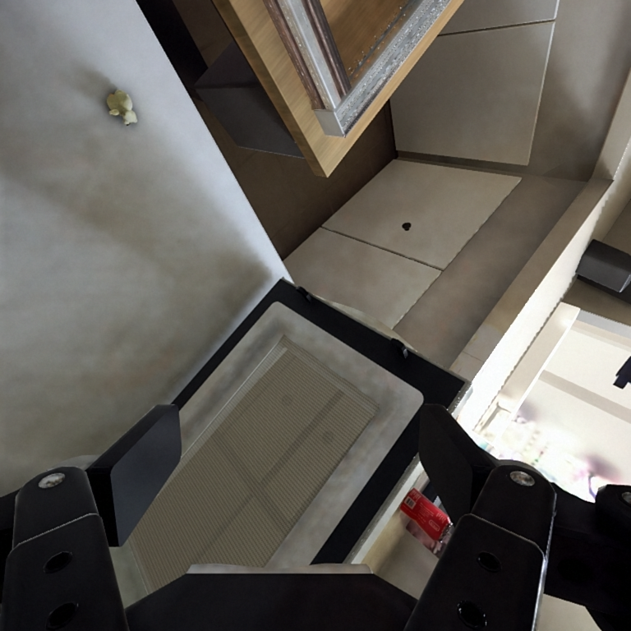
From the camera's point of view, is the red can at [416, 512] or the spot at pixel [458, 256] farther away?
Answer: spot at pixel [458, 256]
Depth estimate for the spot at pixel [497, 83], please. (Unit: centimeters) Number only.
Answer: 111.0
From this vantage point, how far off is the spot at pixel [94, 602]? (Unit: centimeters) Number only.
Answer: 4.0
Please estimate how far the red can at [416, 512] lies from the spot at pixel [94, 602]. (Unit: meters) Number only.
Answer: 0.921
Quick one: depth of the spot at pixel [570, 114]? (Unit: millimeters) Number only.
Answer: 1043
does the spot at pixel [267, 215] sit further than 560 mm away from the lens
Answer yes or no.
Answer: Yes.
